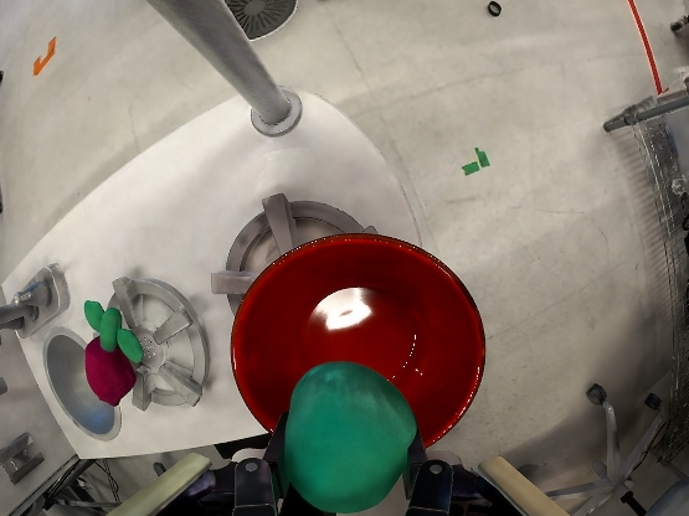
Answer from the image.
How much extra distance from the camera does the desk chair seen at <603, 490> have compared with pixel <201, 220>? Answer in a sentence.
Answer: The desk chair seen at <603, 490> is farther by 288 mm.
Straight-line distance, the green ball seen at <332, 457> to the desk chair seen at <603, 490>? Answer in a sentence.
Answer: That's roughly 1132 mm.
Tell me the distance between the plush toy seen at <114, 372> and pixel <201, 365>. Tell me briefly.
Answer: Estimated: 85 mm.
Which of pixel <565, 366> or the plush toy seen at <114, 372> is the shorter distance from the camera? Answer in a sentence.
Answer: The plush toy seen at <114, 372> is the nearer one.
